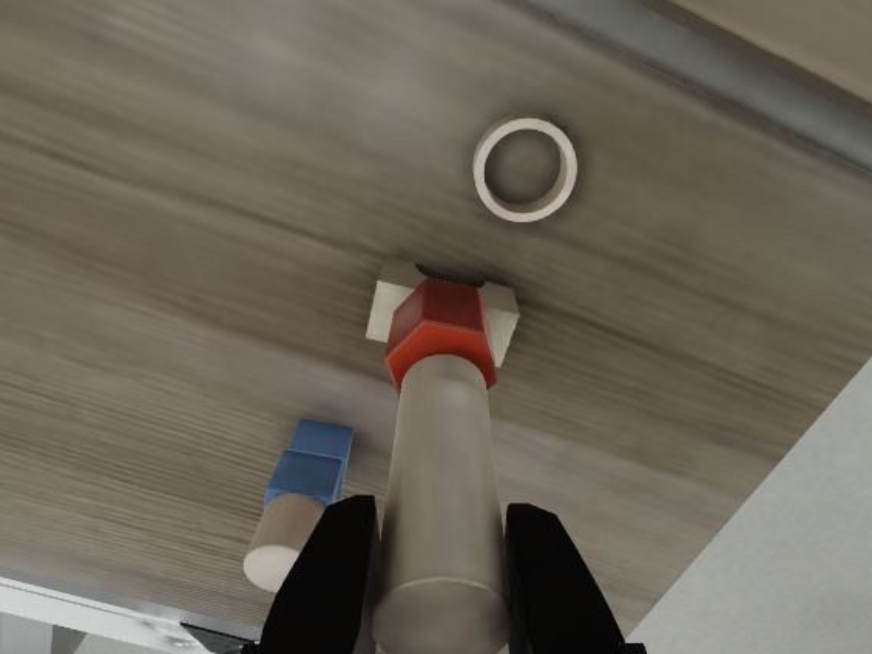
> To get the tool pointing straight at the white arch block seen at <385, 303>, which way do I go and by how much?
left: 2.5cm / up: 1.1cm
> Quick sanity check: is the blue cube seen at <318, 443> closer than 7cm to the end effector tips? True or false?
false
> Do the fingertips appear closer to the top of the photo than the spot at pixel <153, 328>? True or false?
false
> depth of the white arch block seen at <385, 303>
22.1cm
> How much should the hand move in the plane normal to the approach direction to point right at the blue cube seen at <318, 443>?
left: 6.5cm / down: 7.2cm
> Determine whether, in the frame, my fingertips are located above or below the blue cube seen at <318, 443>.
below
